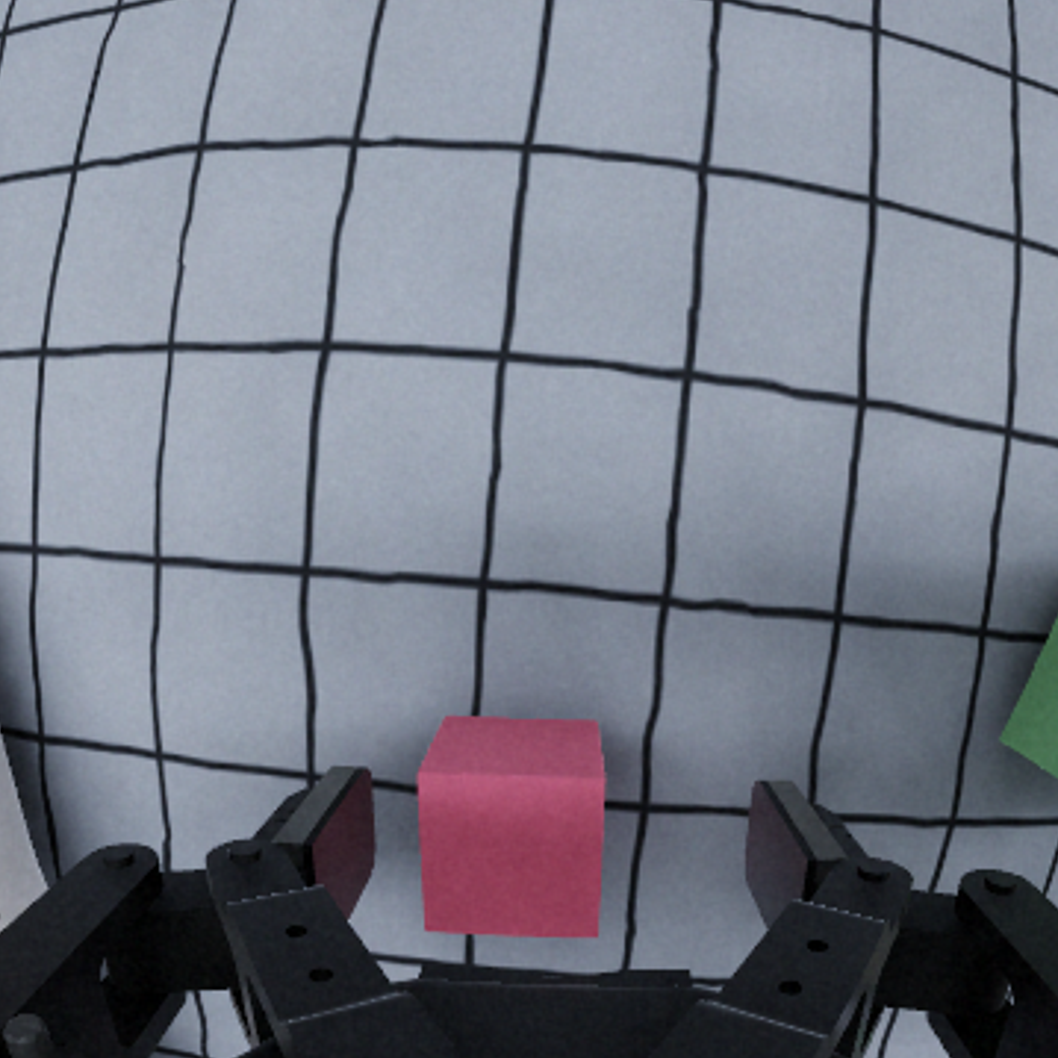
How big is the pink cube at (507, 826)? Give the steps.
Actual size: about 3.4 cm
Endpoints: (418, 826), (604, 826)
Size in pixels = 604 - 418 = 186 px
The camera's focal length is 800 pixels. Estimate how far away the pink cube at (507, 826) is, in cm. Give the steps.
Distance from the camera = focal length * actual size / size in pixels = 800 * 3.4 / 186 = 14.6 cm
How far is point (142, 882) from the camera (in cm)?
9.2
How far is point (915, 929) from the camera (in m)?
0.101
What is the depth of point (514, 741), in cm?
15.7
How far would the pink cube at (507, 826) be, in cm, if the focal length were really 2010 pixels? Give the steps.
Distance from the camera = focal length * actual size / size in pixels = 2010 * 3.4 / 186 = 36.7 cm
